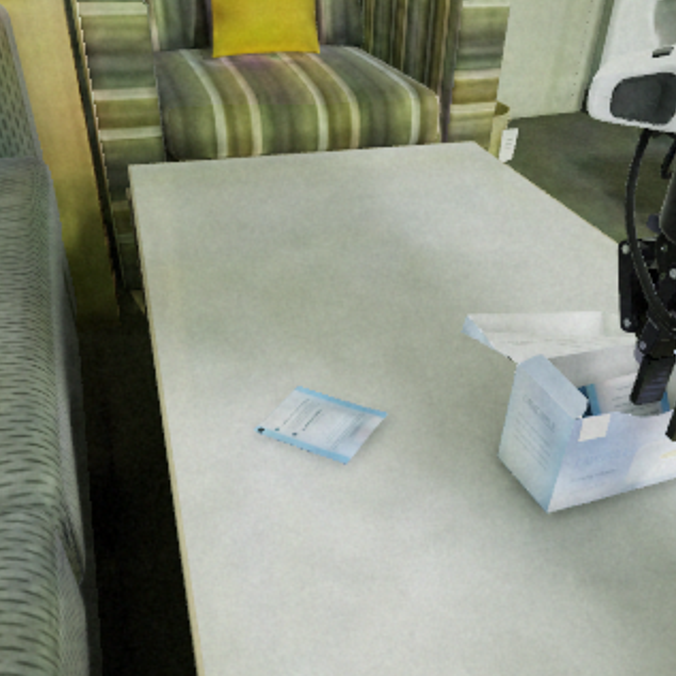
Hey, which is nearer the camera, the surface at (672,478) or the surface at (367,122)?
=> the surface at (672,478)
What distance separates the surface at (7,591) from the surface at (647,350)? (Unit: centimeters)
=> 42.9 cm
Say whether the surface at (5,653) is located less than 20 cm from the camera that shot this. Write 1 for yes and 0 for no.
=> 0
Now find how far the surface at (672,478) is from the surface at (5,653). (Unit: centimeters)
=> 45.5 cm
